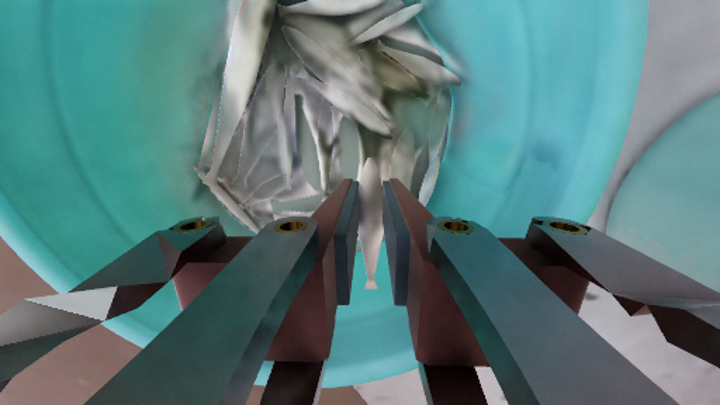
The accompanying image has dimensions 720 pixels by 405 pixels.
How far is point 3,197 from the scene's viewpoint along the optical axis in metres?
0.115

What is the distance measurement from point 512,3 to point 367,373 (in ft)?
0.700

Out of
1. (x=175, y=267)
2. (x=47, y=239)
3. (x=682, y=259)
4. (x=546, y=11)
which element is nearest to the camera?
(x=175, y=267)

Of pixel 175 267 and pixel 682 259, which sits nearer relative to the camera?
pixel 175 267

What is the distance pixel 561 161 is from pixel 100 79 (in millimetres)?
263

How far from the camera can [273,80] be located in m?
0.168

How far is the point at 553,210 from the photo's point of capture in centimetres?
10.8

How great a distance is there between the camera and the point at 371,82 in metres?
0.170

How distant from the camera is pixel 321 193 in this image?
198 mm

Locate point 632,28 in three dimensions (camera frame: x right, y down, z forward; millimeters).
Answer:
(98, -63, 82)

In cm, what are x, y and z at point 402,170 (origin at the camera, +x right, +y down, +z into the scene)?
(3.4, -2.5, 17.9)

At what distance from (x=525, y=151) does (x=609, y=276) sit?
120 millimetres

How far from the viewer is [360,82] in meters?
0.170

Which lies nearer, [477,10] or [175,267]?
[175,267]

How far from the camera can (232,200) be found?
19.8cm

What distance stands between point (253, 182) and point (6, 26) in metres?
0.135

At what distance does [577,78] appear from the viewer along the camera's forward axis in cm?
9.6

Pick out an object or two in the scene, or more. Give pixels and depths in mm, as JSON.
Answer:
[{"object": "small silver fish", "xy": [369, 248], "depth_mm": 111}]
